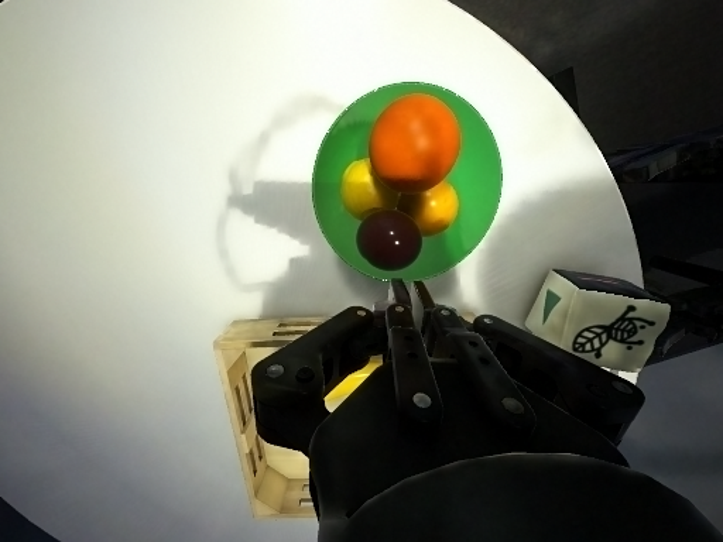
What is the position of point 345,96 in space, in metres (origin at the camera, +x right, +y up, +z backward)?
(-0.016, 0.173, -0.273)

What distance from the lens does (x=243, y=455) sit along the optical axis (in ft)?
1.130

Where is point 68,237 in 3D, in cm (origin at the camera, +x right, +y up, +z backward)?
(-33.9, 3.8, -31.7)

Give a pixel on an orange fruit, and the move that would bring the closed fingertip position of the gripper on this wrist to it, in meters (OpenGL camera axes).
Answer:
(425, 155), offset (0.017, 0.094, -0.015)

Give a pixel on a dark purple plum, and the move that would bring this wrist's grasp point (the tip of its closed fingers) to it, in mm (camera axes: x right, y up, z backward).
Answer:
(390,242), offset (-4, 38, -49)

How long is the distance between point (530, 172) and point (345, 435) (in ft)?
1.063

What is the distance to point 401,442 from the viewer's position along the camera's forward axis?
7.0 centimetres

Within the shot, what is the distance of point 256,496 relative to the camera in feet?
1.219

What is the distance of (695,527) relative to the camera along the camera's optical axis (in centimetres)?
3.6

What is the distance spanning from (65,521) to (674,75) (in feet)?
6.289

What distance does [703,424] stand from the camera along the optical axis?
959 mm

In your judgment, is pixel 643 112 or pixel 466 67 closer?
pixel 466 67

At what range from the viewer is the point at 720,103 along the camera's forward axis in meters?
0.926

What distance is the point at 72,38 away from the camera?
0.852 feet

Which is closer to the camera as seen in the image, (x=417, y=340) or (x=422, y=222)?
(x=417, y=340)

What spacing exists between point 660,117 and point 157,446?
5.363 ft

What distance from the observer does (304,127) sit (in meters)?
0.281

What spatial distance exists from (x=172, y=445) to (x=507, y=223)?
557mm

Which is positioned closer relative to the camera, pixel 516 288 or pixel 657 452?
pixel 516 288
